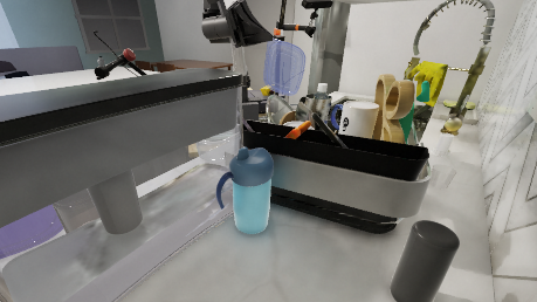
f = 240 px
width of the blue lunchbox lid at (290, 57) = 12.2 cm
